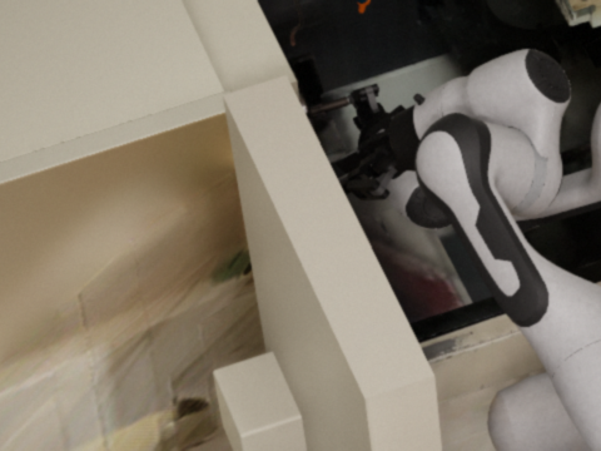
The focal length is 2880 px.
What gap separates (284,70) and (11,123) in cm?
32.5

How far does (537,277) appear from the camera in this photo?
3.056 meters

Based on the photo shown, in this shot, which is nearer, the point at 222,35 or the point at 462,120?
the point at 462,120

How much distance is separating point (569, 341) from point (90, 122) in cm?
63.9

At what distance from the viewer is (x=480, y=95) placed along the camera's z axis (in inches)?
126.23

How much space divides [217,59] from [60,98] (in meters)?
0.194

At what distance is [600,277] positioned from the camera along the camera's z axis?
3.824 m

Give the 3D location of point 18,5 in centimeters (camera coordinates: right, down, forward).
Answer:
(-33.9, -26.4, 346.1)

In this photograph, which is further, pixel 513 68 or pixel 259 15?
pixel 259 15

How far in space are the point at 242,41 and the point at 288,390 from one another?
417mm

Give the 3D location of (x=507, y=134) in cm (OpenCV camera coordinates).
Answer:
(22.8, -10.0, 316.1)

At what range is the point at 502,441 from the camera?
337.3 cm

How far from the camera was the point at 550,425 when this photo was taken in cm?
333.1

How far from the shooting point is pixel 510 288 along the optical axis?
3.069 metres

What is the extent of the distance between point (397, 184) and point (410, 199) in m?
0.032

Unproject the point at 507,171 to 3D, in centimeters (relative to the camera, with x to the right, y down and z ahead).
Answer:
(22.6, -5.9, 314.1)

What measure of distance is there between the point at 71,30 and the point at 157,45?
0.109 meters

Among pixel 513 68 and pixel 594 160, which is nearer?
pixel 513 68

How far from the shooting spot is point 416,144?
3289 millimetres

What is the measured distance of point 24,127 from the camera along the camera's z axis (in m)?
3.324

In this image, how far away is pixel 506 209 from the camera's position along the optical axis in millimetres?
3096
